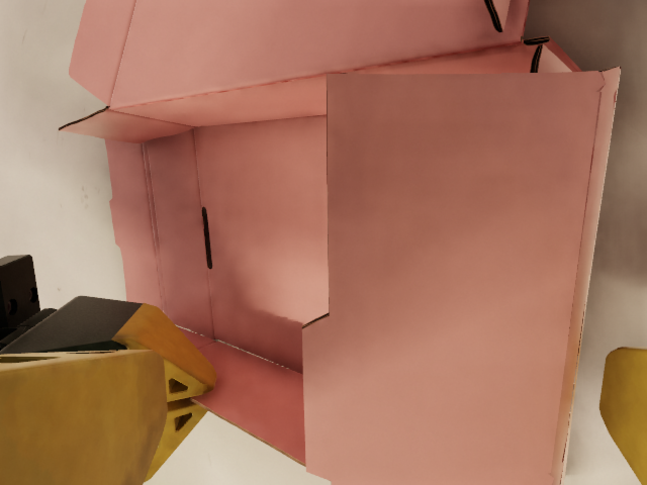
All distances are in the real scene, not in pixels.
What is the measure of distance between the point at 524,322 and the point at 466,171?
0.025m

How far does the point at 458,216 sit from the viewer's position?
2.43 inches

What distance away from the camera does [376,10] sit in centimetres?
8.8

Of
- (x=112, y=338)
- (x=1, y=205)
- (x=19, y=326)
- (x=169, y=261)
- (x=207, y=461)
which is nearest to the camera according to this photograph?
(x=112, y=338)

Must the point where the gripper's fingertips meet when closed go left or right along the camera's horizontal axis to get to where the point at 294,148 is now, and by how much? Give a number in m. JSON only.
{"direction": "left", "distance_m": 0.022}

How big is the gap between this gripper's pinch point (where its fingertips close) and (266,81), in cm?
7.3

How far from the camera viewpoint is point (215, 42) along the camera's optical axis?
0.122 m

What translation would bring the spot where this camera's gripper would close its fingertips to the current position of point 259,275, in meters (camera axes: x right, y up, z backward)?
(-0.038, 0.012, -0.100)

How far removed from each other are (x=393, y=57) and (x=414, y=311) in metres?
0.048

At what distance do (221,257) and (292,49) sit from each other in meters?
0.112

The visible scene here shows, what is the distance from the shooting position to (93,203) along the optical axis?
28.4 cm

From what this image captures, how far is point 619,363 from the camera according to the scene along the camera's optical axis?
7.5cm

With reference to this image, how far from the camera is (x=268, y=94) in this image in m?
0.118

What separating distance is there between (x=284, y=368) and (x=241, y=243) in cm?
5.4

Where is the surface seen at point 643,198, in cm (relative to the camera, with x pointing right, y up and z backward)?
(6.9, 1.0, -9.6)

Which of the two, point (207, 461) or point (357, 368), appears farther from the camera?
point (207, 461)

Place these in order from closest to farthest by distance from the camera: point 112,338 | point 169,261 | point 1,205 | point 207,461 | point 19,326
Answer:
point 112,338 < point 19,326 < point 169,261 < point 207,461 < point 1,205

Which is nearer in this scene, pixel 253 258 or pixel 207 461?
pixel 253 258

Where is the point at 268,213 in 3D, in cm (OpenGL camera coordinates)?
(-2.1, 1.1, -17.0)

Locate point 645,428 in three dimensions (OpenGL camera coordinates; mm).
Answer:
(50, -29, -70)

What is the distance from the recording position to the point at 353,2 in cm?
9.2

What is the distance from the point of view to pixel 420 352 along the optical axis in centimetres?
6.6

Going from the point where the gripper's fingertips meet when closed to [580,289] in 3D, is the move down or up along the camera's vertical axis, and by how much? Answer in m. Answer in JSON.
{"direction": "up", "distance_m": 0.018}

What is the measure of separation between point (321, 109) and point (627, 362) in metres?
0.101

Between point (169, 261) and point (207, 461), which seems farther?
point (207, 461)

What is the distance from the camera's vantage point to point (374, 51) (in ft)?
0.283
